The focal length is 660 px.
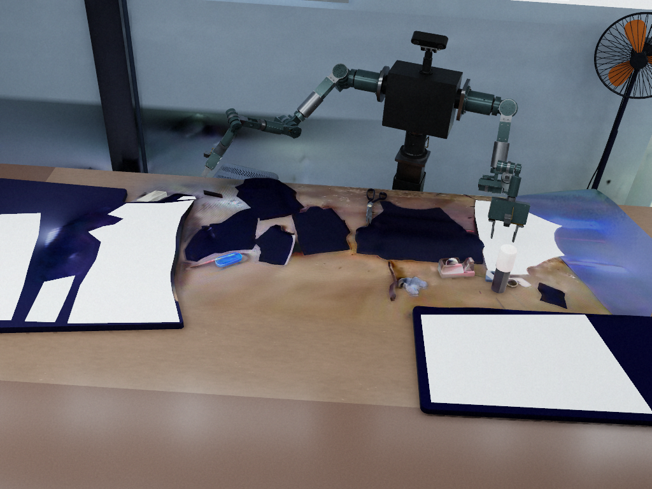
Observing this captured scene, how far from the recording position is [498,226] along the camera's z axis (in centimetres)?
302.2

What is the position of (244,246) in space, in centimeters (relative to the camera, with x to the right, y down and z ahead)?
(-34.2, 0.9, 280.3)

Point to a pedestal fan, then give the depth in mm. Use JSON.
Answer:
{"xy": [638, 62], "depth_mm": 3520}

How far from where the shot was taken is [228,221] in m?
2.94

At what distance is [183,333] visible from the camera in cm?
238.9

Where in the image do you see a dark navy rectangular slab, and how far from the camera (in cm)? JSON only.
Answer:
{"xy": [631, 352], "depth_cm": 239.4}

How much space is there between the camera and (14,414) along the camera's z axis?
81.59 inches

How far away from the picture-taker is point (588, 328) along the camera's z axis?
2.48 m

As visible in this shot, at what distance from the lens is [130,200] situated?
119.36 inches

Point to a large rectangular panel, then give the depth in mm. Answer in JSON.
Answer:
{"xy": [574, 370], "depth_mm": 2309}

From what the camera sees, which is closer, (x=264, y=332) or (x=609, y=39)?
(x=264, y=332)

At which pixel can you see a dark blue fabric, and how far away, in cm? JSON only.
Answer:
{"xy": [393, 229], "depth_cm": 295.7}

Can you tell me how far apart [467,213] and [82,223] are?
1.72 metres

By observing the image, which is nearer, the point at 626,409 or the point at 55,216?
the point at 626,409

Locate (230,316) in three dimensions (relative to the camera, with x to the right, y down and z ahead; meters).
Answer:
(-0.354, 0.268, 2.469)

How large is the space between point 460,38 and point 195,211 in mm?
1918

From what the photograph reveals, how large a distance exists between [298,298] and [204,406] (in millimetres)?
605

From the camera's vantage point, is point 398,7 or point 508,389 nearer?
point 508,389

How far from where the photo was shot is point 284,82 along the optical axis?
404.9 cm

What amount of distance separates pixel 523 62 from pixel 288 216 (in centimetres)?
187.5

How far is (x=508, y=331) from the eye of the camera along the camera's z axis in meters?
2.44
